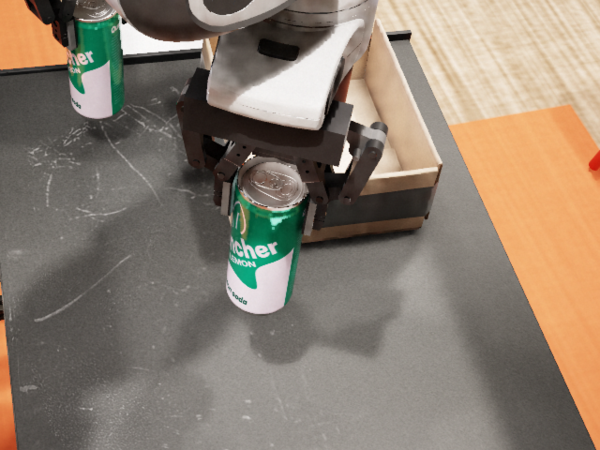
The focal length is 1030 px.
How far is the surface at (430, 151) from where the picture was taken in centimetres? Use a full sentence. The photo places the surface at (430, 151) at a depth of 97.0 centimetres.
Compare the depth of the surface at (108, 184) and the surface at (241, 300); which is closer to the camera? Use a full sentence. Between the surface at (108, 184) and the surface at (241, 300), the one more in the foreground is the surface at (241, 300).
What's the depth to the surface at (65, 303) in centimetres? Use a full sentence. Looking through the camera, the surface at (65, 303) is about 93.4 centimetres away.
